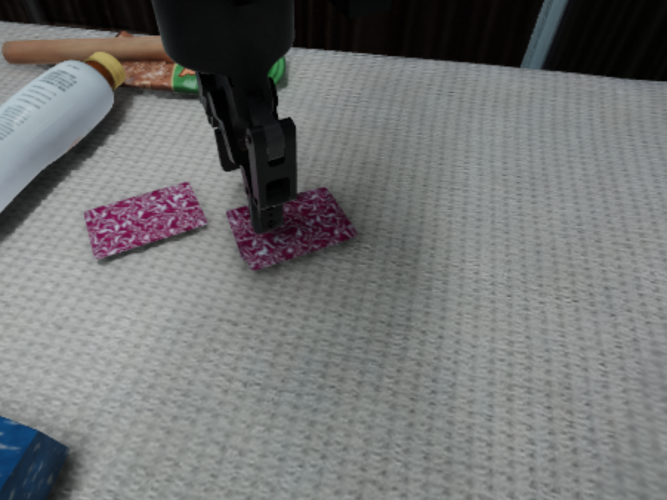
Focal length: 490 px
Input: Is it the case that the surface at (410, 76) lies farther from the camera than the playing card located at (309, 219)?
Output: yes
Input: What's farther from the viewpoint: the surface at (465, 499) or the pink playing cards located at (127, 222)?
Output: Comparing the surface at (465, 499) with the pink playing cards located at (127, 222), the object at greater depth is the pink playing cards located at (127, 222).
Input: What distance separates the surface at (90, 101) from the playing card located at (309, 219) in centimeters?
Output: Straight-line distance, the surface at (90, 101) to the playing card located at (309, 219): 22.8 centimeters.
Input: How far is the surface at (123, 240) from where the picture was taken in centimeters?
Output: The picture puts the surface at (123, 240) at a depth of 36.8 centimeters.
